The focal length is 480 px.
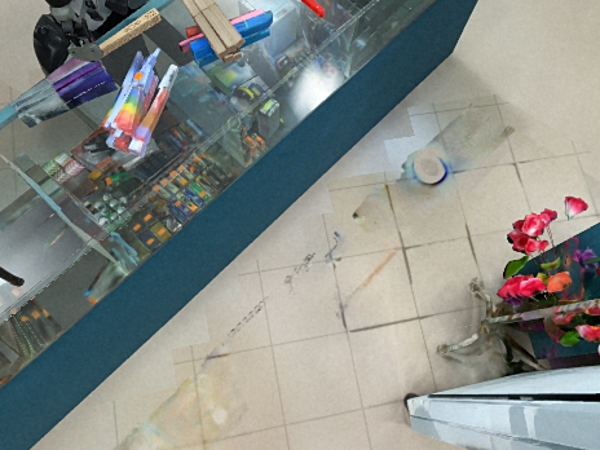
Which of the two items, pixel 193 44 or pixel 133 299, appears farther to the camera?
pixel 133 299

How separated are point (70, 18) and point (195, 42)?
28.1cm

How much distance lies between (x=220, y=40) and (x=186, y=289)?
96.4 cm

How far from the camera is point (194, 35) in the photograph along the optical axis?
46.28 inches

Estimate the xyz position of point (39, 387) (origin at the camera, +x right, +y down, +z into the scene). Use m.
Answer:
(-0.757, 0.479, 1.400)

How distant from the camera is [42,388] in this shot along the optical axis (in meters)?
1.421

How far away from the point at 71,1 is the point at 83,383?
1.243 meters

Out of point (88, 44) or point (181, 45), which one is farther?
point (181, 45)

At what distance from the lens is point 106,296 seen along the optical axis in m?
1.310

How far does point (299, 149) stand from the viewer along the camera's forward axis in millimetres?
1655

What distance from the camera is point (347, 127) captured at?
6.230ft

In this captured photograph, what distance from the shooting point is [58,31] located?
74.42 inches

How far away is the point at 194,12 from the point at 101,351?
1.073 metres

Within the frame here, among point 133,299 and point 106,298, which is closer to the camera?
point 106,298

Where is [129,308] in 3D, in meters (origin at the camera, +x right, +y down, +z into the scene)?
(-0.524, 0.264, 1.495)

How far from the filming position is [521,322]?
165.4 cm

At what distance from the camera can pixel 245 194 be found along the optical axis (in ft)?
5.128
